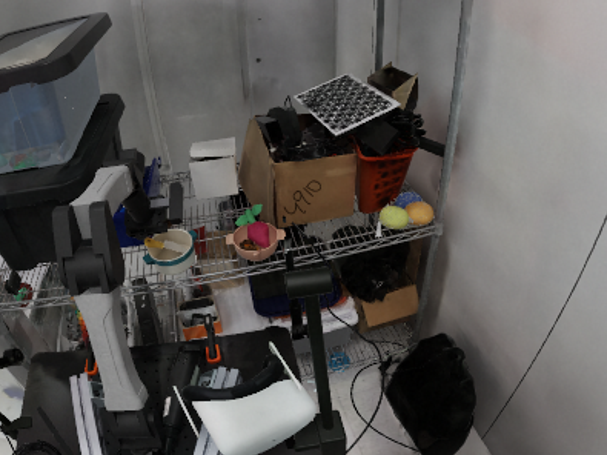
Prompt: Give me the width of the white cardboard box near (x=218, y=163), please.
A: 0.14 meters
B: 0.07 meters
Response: A: 0.14 meters

